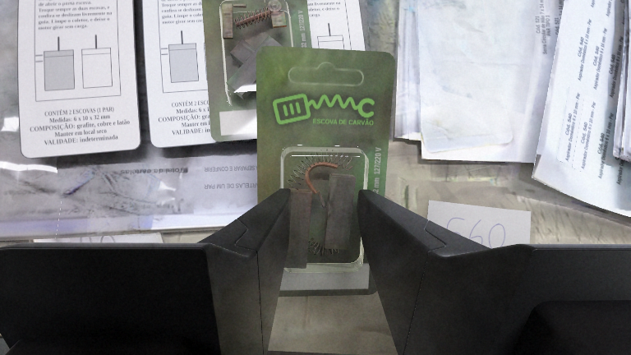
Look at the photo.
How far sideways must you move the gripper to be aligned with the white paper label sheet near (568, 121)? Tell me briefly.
Probably 141 mm to the right.
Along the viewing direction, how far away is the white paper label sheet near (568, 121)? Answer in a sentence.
It's about 154 mm away.
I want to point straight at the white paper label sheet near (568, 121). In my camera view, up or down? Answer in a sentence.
Camera frame says up.
